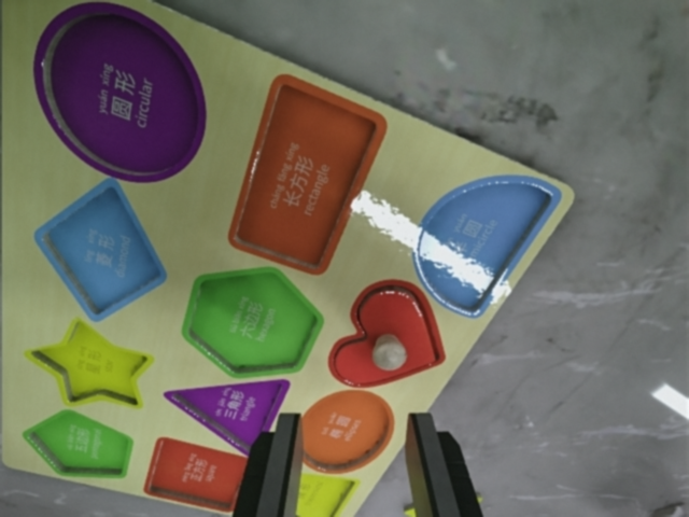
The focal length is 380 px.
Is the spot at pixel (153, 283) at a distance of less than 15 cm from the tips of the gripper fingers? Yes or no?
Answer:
yes
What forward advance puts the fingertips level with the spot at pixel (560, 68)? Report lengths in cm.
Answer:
Approximately 4.7 cm.
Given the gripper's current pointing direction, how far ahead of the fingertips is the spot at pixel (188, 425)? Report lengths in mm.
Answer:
The spot at pixel (188, 425): 43 mm.
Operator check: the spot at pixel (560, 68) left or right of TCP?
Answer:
Should be right.
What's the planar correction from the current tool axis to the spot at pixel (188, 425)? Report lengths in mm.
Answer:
The alignment correction needed for the spot at pixel (188, 425) in the gripper's frame is 76 mm to the left and 41 mm down.
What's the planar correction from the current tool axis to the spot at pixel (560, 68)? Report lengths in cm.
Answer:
Move the gripper 6.3 cm to the right and 10.8 cm up.
